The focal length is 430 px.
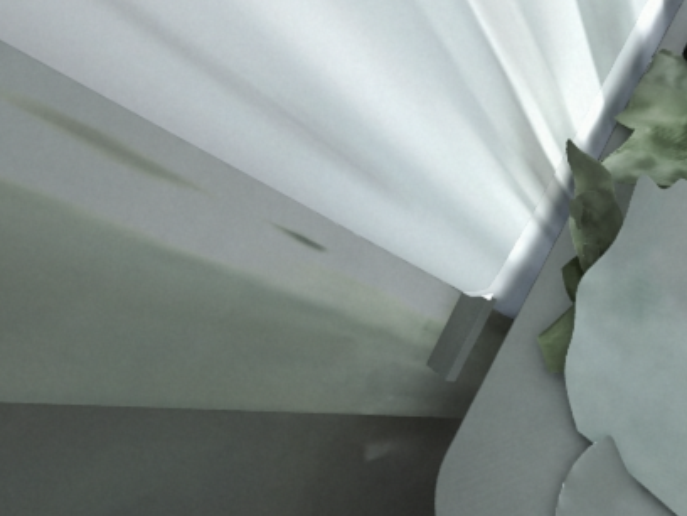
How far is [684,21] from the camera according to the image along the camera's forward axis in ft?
1.21

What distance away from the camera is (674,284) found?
0.637 ft

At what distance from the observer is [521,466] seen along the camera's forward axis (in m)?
0.38

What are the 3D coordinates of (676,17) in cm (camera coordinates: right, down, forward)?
(38.5, -26.8, 37.5)

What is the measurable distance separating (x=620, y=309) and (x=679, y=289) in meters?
0.08

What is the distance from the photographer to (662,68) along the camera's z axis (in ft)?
1.22

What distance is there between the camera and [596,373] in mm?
309

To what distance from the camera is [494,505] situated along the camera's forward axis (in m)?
0.39

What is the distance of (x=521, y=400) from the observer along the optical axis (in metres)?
0.39

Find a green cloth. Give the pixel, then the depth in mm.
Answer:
(674, 105), 346 mm

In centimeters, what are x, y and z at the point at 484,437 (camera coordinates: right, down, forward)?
(15.8, 17.2, 41.0)

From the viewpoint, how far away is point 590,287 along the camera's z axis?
298 millimetres

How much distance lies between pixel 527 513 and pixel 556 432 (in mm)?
72
